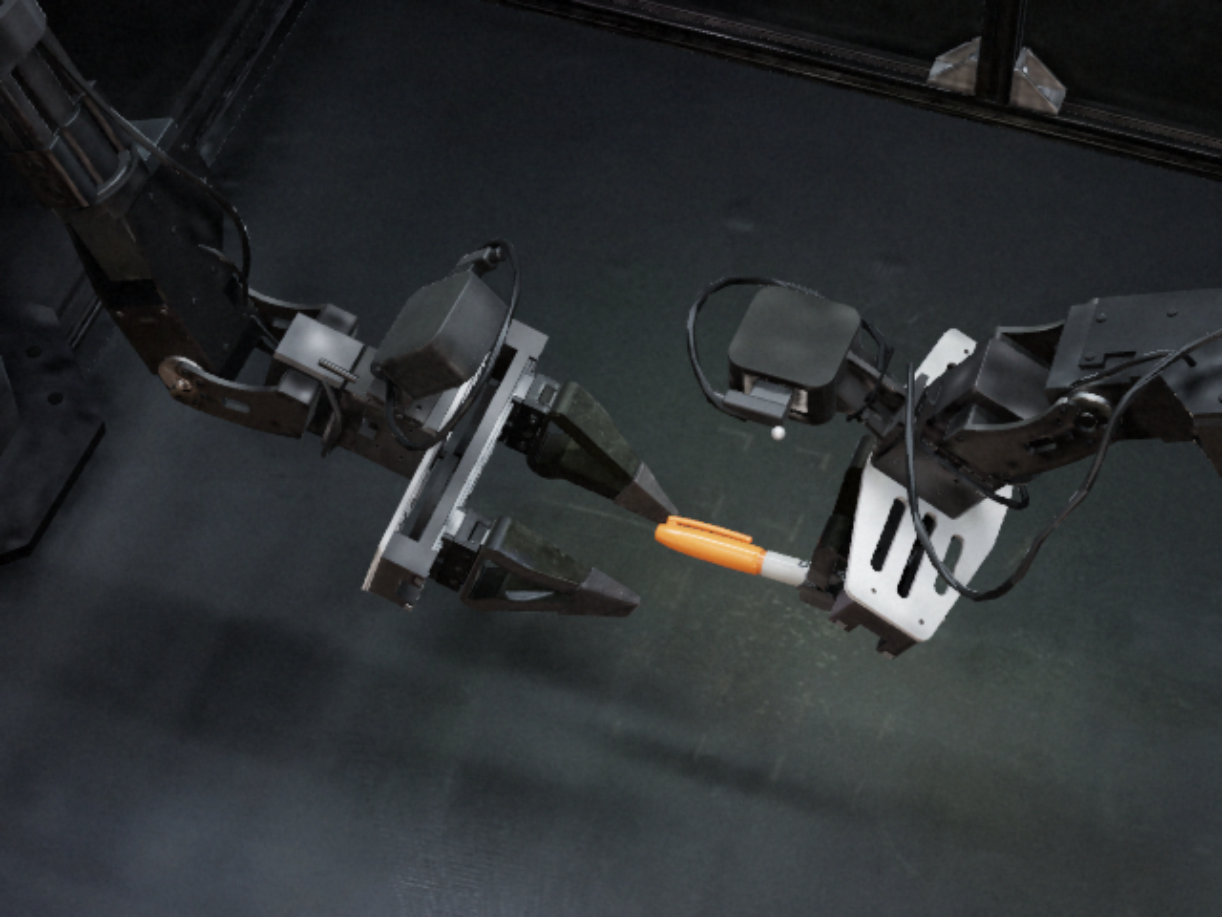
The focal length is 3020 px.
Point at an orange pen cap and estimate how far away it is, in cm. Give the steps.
Position in the image: (669, 535)
Opposite edges: (658, 527), (757, 557)
Span in the image = sqrt((757 - 658)**2 + (557 - 527)**2) = 103 px
Real span ~ 4.9 cm
Depth = focal length * real span / span in the image = 3020 * 4.9 / 103 = 143.7 cm
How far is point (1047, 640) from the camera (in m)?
1.49
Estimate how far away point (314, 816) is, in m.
1.43
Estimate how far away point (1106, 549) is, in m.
1.52
